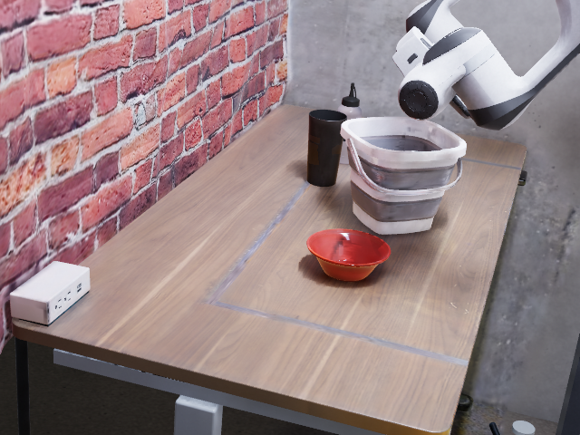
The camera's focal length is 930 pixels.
How big is the depth gap between the point at <249, 48> and the red bowl at <356, 256>, in m? No need to be exact.
=> 0.6 m
is the camera less than 4 m away from the black cup at <323, 157>
=> yes
Say the depth of the white power outlet box at <70, 278>. (Unit: m) No need to be exact.
=> 1.6 m
Tell me how far into the scene the point at <244, 189> sits, measured from the camera. (Unit: m) No need to be exact.
=> 2.1 m
Say which is nearer to the lens: the point at <573, 169> or the point at <178, 427>.
=> the point at <178, 427>
